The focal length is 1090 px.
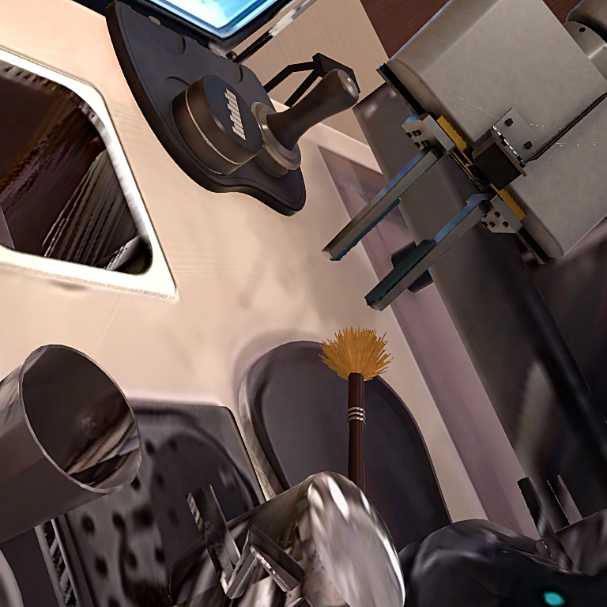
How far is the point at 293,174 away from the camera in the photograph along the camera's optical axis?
2.911ft

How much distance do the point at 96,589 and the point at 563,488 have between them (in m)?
0.330

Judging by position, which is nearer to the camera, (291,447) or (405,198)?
(291,447)

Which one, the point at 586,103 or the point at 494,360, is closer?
the point at 586,103

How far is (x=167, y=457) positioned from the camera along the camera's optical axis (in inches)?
22.00

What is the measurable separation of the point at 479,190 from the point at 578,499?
275 mm

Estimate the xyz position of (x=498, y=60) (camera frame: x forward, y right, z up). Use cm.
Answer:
(63.8, 11.4, 14.2)

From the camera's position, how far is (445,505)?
80.1cm

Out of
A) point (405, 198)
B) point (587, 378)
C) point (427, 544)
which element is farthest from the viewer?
point (405, 198)

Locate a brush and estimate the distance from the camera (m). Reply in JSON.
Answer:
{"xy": [356, 363], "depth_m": 0.748}

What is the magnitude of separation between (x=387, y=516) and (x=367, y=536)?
229mm

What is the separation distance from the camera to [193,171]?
0.748m

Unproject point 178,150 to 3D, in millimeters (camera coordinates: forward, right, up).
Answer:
(740, -85, 104)

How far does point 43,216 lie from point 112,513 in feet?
0.871

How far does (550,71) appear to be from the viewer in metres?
0.646

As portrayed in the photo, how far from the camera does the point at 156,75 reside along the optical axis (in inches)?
30.30

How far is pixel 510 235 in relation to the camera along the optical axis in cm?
88.4

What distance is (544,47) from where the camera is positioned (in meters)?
0.644

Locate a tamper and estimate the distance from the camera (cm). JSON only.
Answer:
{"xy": [282, 152], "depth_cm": 84.0}
